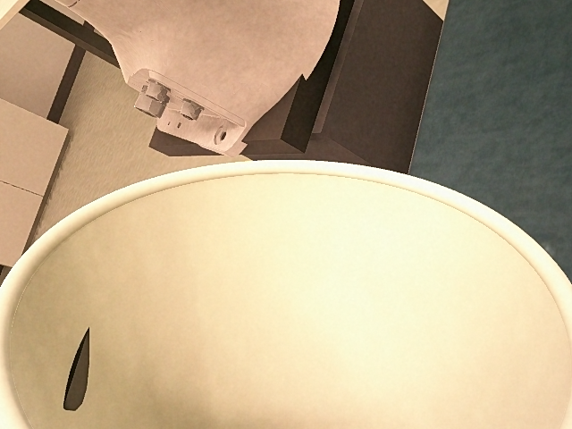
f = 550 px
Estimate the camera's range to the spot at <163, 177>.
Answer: 9.9 cm
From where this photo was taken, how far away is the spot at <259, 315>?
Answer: 11.7 cm
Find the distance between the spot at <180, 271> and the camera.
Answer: 10.7 cm
